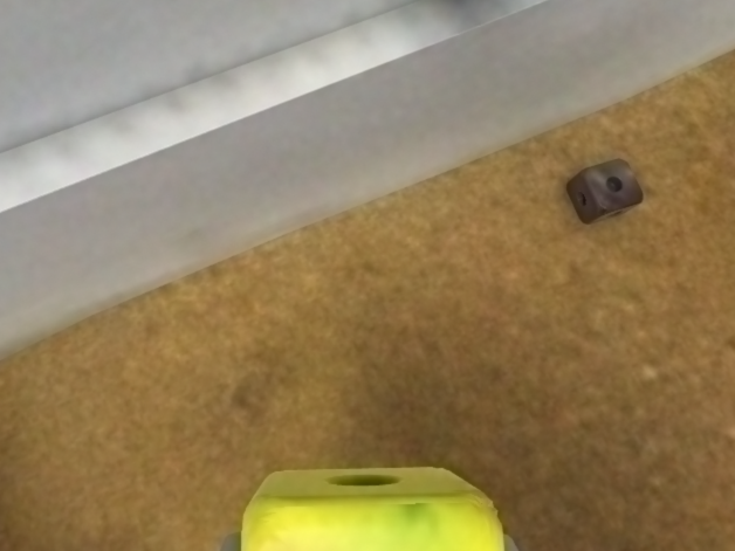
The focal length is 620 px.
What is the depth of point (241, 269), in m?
0.449
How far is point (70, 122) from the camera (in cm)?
20.7
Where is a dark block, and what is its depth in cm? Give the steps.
Position in the image: (606, 192)
Opposite edges: (573, 204), (635, 177)
Apparent span = sqrt((635 - 573)^2 + (204 - 177)^2) = 68 px
Real span ≈ 4.6 cm
Depth = focal length * real span / apparent span = 620 * 4.6 / 68 = 41.9 cm
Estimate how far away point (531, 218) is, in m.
0.462
